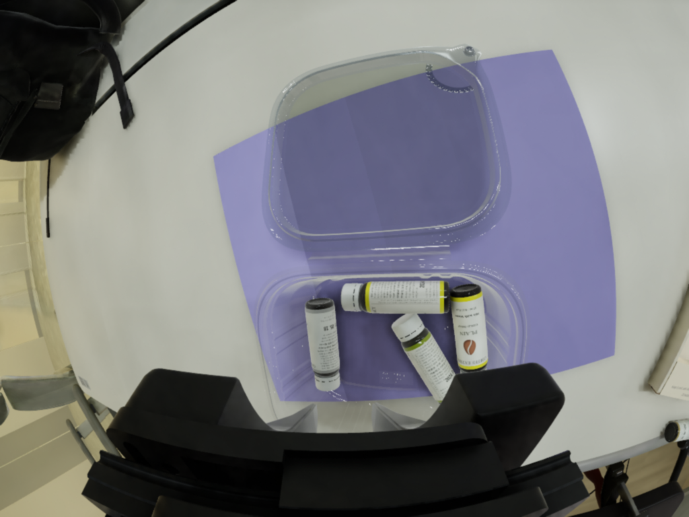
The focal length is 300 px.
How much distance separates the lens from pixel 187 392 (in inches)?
1.64

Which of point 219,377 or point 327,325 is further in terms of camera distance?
point 327,325

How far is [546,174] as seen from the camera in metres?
0.179

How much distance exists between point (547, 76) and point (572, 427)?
310mm

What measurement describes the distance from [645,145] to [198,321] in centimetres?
47.9

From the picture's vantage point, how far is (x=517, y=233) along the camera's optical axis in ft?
0.634

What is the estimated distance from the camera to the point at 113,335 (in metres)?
0.399

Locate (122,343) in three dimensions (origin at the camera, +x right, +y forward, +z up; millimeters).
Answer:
(-374, 391, -143)

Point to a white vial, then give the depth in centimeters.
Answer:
(320, 355), 23.0 centimeters

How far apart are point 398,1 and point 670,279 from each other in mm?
343

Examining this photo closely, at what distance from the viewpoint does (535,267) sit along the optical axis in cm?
19.2

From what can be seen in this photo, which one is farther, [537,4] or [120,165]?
[120,165]

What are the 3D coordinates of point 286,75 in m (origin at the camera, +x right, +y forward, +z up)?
(-0.053, 0.234, 0.168)

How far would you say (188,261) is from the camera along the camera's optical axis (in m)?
0.302

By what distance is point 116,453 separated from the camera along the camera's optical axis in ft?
2.115

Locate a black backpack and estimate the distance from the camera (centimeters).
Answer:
(57, 98), 26.8 centimeters

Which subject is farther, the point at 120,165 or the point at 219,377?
the point at 120,165

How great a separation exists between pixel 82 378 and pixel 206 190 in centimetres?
71.3

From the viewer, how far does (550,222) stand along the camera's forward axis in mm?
183
